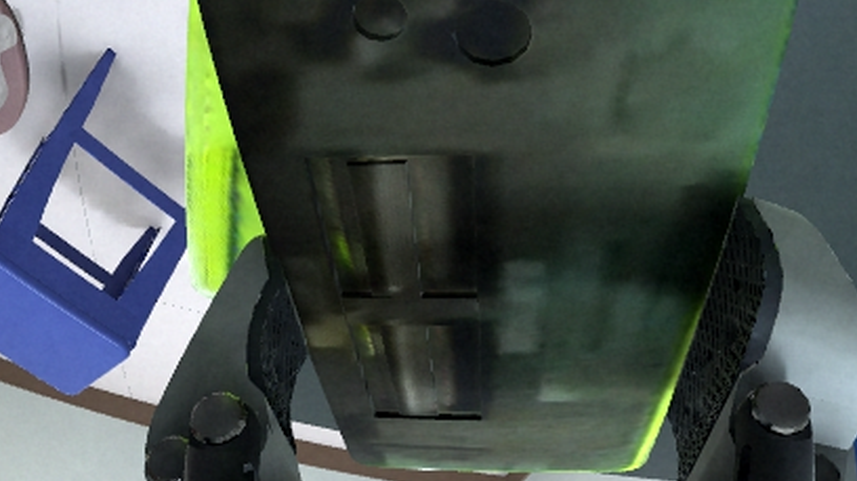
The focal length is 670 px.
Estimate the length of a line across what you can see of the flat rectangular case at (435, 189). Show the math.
Physical size ~ 7.8 cm
Edges: (252, 189), (745, 189)
Apparent size = 745 - 252 = 493 px
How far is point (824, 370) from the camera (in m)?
0.08
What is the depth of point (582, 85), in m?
0.09
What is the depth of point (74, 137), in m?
0.89
